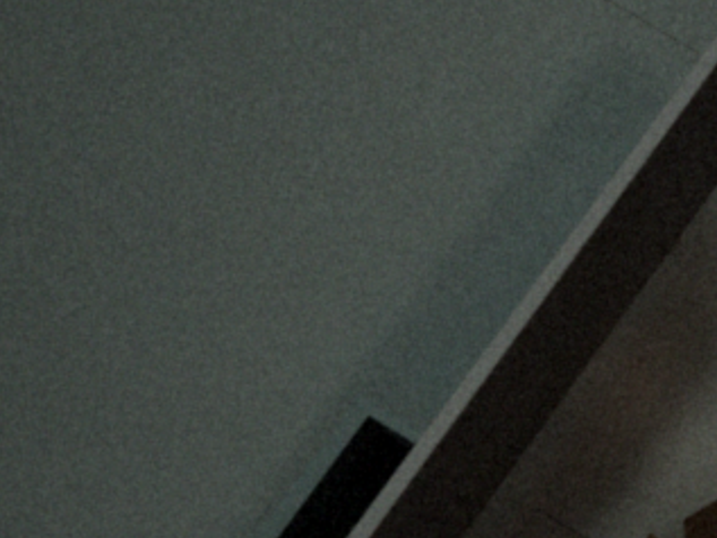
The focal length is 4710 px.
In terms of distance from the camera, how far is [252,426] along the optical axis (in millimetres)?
4611

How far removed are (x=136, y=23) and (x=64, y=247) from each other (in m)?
0.263

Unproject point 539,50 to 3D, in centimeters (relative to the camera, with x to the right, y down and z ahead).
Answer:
(18.4, -22.2, 479.4)

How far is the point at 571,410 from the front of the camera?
4615mm

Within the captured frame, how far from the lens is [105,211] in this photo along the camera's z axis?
4.717 metres

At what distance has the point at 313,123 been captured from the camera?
4760 mm

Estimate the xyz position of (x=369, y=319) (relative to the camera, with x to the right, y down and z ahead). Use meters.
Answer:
(0.011, 0.050, 4.661)

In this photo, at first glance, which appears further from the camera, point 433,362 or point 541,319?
point 433,362

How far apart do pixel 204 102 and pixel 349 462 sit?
424mm

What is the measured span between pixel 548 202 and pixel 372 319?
219 millimetres

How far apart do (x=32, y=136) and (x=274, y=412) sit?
15.47 inches

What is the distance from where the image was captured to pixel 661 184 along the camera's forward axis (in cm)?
446.6

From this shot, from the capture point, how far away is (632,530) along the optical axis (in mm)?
4558

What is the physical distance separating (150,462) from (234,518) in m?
0.102

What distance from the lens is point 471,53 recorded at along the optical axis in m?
4.794

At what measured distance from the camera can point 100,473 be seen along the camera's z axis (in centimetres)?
459.0

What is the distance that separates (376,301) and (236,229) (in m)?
0.161

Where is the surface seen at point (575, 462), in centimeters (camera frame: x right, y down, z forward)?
(21.2, 18.8, 459.1)

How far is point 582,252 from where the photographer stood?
14.181 ft

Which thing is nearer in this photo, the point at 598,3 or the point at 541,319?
the point at 541,319
